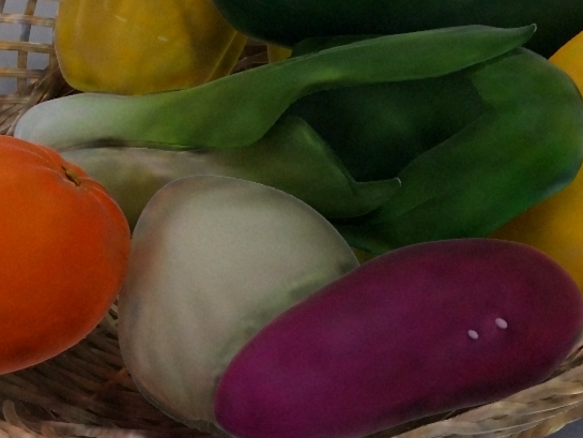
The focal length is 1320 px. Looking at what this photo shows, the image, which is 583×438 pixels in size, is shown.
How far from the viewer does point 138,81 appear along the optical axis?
0.427 m

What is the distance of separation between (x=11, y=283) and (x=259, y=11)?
0.119 m

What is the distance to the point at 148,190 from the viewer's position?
412 mm

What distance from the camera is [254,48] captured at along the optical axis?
495 millimetres

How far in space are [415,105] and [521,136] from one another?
6.2 centimetres

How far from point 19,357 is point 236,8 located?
0.126m

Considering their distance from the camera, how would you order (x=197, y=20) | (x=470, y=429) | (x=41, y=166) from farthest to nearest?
1. (x=197, y=20)
2. (x=41, y=166)
3. (x=470, y=429)

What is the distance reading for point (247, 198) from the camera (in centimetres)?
35.5

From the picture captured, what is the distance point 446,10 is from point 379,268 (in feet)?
0.369

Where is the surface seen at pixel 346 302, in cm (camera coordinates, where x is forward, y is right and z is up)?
(33.0, 1.4, -2.1)

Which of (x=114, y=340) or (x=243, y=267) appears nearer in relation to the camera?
(x=243, y=267)

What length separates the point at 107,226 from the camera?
358 millimetres

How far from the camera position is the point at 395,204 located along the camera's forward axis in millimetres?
375

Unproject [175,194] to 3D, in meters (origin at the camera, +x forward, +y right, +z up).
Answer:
(0.364, -0.032, 0.007)

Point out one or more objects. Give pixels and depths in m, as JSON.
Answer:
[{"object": "purple eggplant", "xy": [380, 358], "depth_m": 0.325}]

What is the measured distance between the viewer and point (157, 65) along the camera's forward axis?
42.2 cm

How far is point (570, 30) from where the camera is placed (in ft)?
1.430
